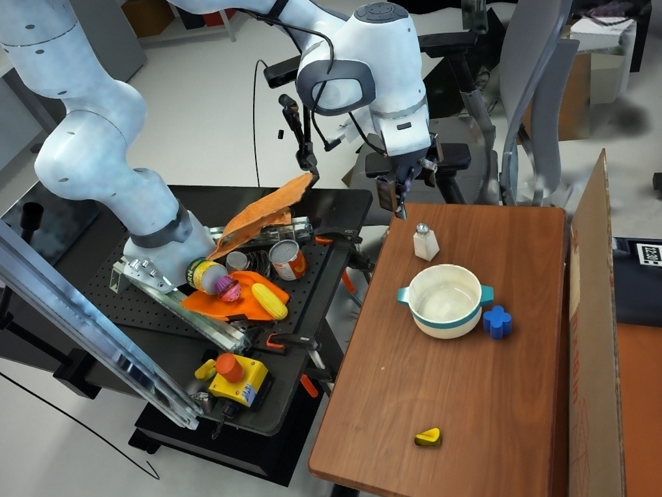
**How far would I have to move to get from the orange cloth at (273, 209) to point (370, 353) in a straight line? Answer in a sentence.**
As the crow flies, the orange cloth at (273, 209) to point (370, 353) is 39.0 cm.

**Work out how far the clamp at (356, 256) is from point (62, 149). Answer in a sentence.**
The clamp at (356, 256) and point (62, 149) are 59.3 cm apart.

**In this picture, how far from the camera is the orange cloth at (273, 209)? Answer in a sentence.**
In camera coordinates, the orange cloth at (273, 209) has a depth of 106.8 cm.

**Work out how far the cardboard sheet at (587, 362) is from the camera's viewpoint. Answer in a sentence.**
Looking through the camera, the cardboard sheet at (587, 362) is about 69.0 cm away.

